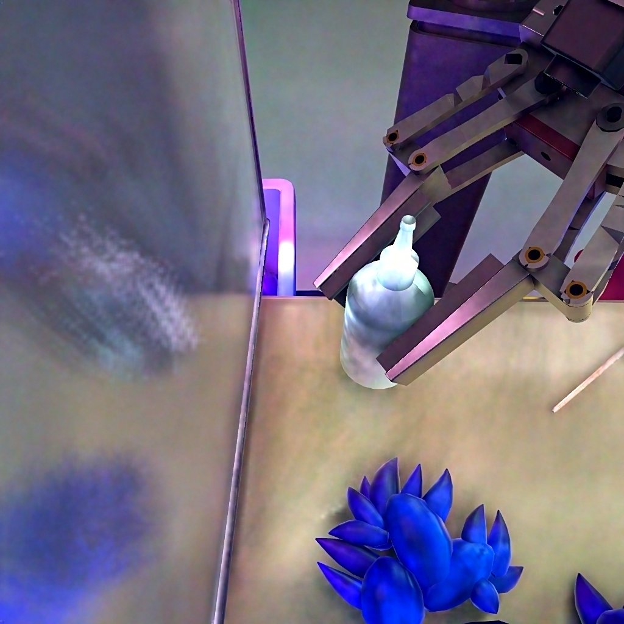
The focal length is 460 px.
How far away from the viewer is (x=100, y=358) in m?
0.082

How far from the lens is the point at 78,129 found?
0.074 meters

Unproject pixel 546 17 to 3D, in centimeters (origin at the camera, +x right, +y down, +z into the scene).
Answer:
(8.9, -11.1, 17.5)

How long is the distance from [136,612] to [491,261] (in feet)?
0.510

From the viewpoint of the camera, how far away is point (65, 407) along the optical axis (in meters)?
0.072

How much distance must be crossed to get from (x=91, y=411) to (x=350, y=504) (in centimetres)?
15.3

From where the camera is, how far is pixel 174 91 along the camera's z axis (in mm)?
115

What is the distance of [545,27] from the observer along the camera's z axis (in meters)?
0.174

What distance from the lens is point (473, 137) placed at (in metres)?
0.184

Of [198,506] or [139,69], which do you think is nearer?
[139,69]

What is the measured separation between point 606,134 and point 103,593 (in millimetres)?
195

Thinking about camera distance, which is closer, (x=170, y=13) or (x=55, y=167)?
(x=55, y=167)

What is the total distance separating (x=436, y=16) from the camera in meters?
0.544

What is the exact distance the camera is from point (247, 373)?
0.261m

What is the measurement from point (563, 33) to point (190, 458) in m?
0.171

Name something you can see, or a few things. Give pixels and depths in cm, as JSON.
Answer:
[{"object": "bottle nozzle", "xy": [394, 273], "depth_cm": 17.5}, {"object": "thin pale stick", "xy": [579, 388], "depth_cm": 26.1}]

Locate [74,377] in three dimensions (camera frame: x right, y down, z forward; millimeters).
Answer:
(-38, 10, 74)

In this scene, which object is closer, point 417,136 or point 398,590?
point 398,590
